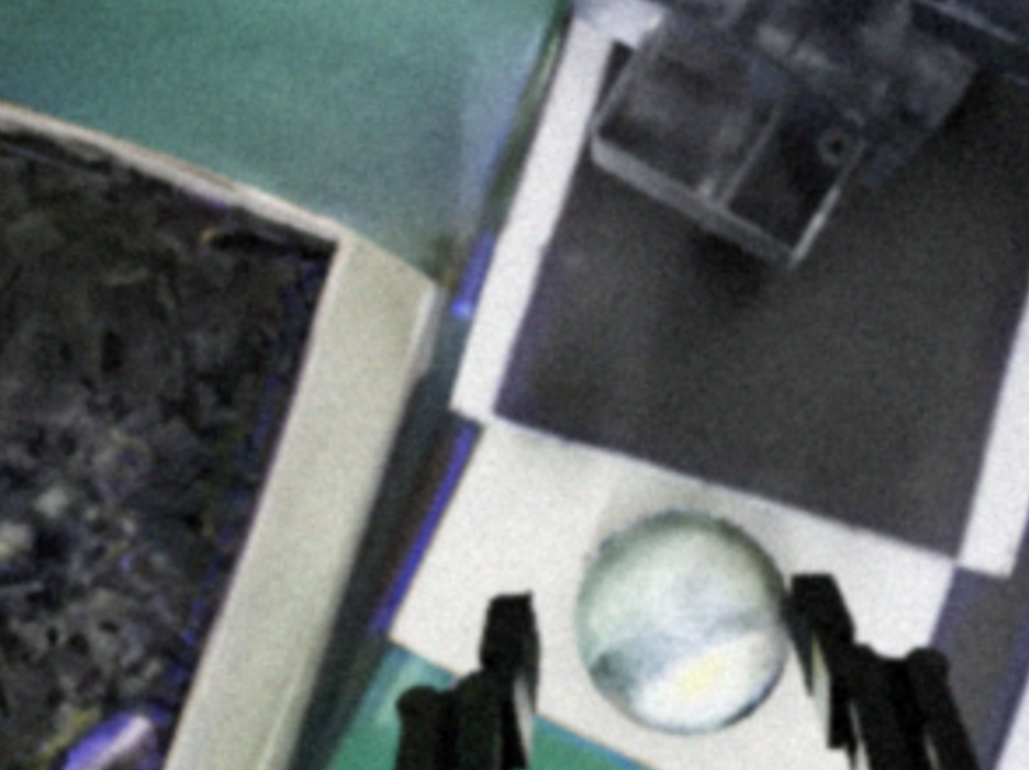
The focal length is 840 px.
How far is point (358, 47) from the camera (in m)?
0.243
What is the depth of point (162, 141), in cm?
24.1
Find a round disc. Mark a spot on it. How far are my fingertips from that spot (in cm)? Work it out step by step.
Where the fingertips would meet: at (663, 611), depth ≈ 17.9 cm
Round disc: at (712, 659), depth ≈ 19.7 cm
Forward = object depth - fingertip depth = 19.7 - 17.9 = 1.8 cm
Right of the fingertips ≈ 1.3 cm
Down from the fingertips ≈ 1.7 cm
Total distance = √(forward² + right² + down²) = √(1.8² + 1.3² + 1.7²) = 2.8 cm
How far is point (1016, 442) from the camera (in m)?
0.213
